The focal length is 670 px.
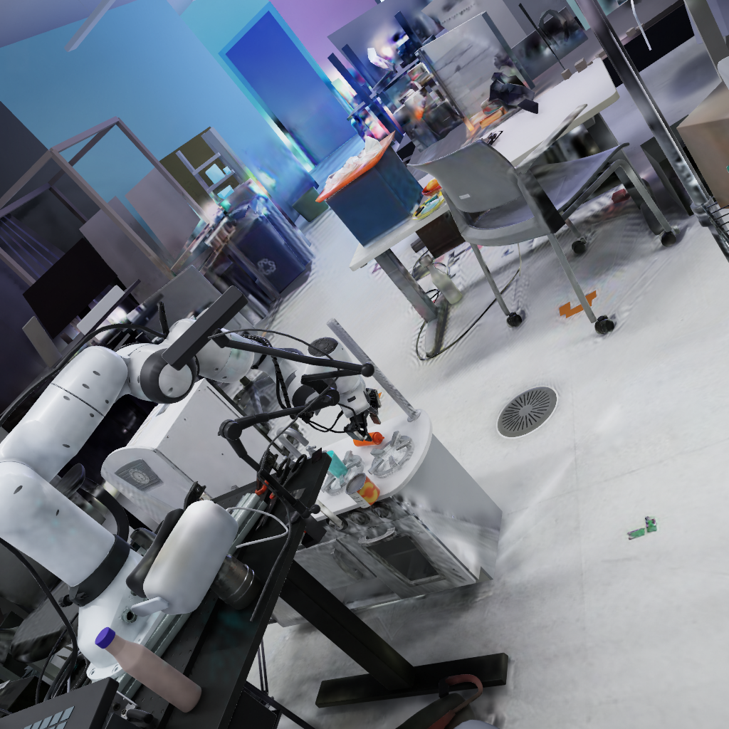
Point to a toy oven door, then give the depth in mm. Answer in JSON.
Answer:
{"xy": [390, 553], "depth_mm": 1784}

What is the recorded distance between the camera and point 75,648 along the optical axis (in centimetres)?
119.5

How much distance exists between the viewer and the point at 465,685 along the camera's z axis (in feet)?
5.204

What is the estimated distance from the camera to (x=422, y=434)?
5.580ft

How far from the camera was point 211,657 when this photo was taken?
111.3 centimetres

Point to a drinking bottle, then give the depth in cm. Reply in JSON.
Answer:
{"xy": [187, 696], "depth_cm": 103.5}

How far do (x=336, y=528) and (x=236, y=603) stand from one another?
61.8cm

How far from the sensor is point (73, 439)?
117.2 centimetres

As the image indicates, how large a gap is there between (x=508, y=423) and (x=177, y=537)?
4.682 ft

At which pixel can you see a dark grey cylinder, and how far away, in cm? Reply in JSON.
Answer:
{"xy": [235, 586], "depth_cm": 113.7}

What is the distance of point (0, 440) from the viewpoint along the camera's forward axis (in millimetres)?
2561

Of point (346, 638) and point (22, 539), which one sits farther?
point (346, 638)

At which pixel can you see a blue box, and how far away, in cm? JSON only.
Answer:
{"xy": [386, 182], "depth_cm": 270.5}

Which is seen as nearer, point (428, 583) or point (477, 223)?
point (428, 583)

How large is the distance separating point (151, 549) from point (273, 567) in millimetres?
207

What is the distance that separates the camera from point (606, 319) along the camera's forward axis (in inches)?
90.03

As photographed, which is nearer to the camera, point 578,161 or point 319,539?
point 319,539

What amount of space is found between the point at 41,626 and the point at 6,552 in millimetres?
342

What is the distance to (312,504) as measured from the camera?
4.237 ft

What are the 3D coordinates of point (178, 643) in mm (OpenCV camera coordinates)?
(-330, 495, 1188)

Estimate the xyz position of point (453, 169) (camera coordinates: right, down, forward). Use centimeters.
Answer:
(29.6, -65.2, 223.8)
